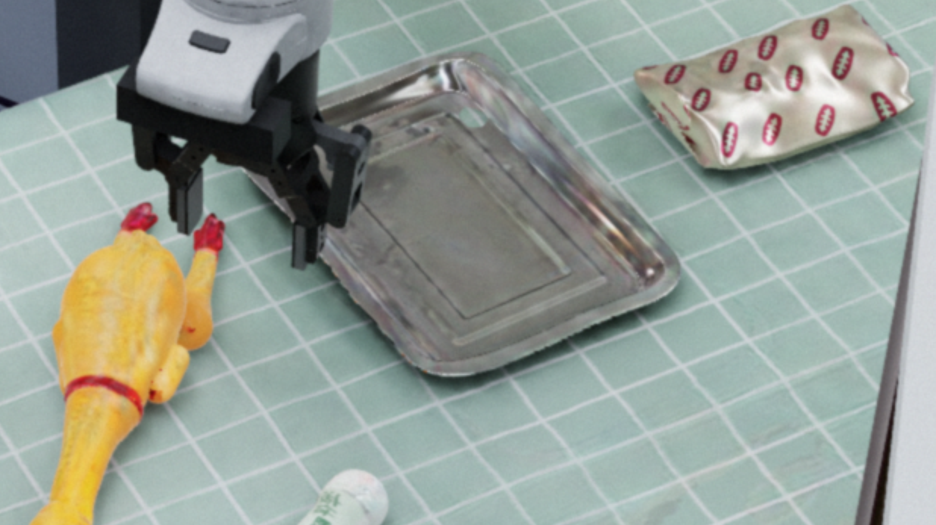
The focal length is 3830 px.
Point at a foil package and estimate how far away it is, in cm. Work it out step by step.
Pixel: (717, 93)
Edges: (666, 127), (899, 55)
Size in the image = √((899 - 666)² + (127 - 55)²) = 244 px
Physical size ≈ 15.6 cm
Distance = focal length × physical size / size in the image = 3830 × 15.6 / 244 = 244.9 cm
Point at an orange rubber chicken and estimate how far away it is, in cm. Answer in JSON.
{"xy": [114, 369], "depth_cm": 219.7}
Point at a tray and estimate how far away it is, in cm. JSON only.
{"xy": [514, 250], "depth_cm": 233.4}
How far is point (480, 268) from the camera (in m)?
2.323
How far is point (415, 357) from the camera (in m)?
2.251
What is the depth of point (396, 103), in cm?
242.4
